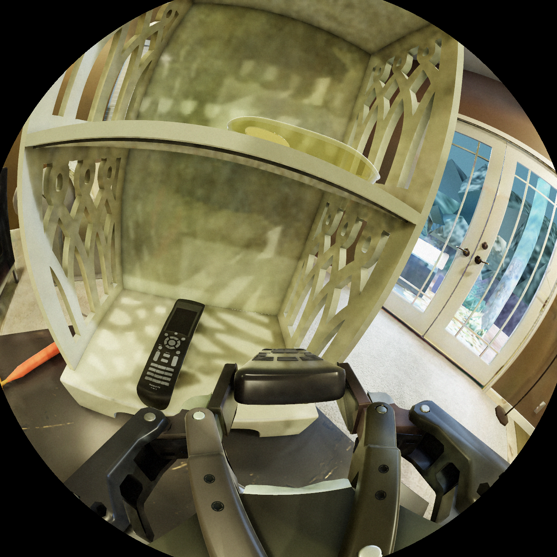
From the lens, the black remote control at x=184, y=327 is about 32 cm away.
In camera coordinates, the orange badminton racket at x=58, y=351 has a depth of 22 cm.
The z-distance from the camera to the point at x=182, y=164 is 28 cm.
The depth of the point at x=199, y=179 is 30 cm.
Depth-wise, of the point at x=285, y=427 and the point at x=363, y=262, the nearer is the point at x=363, y=262.
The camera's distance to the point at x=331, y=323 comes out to 27 cm.
